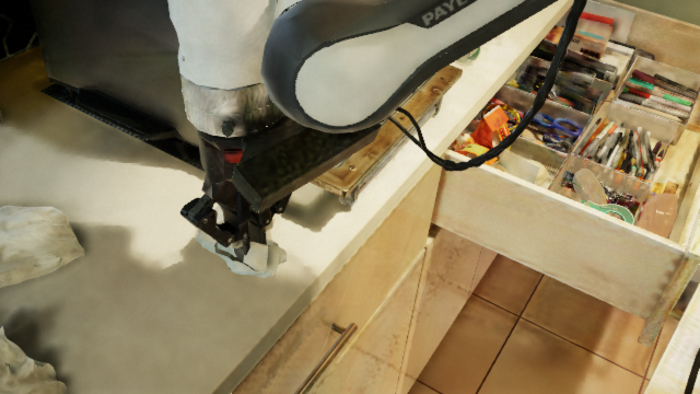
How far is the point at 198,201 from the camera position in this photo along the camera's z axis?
636mm

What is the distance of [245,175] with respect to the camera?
0.536 m

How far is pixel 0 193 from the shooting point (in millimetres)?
841

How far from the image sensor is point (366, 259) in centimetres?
91.9

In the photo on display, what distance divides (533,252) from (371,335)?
0.292 m

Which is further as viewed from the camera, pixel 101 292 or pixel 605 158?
pixel 605 158

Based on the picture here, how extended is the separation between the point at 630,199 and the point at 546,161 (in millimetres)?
162

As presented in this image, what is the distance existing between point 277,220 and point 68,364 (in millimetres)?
287

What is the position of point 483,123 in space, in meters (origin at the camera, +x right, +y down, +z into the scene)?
(0.241, -0.133, 1.234)

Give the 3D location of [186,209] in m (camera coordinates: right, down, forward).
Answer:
(-0.151, 0.012, 0.635)

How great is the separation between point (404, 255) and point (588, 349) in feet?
3.445

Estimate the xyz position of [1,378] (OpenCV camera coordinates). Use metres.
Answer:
(-0.317, 0.165, 0.624)

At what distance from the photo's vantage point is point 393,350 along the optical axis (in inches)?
50.62

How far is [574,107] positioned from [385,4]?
1084 mm

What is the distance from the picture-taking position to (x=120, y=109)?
914 millimetres

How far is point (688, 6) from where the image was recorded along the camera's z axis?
5.045 ft

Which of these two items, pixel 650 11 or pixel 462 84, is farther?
pixel 650 11

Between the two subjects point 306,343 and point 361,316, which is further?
point 361,316

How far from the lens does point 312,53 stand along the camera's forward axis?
0.434 meters

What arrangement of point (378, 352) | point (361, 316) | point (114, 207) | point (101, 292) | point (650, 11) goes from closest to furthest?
point (101, 292), point (114, 207), point (361, 316), point (378, 352), point (650, 11)

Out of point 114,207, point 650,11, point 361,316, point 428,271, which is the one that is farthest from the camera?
point 650,11

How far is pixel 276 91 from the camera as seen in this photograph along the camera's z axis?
0.465 meters

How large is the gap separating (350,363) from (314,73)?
2.309 feet
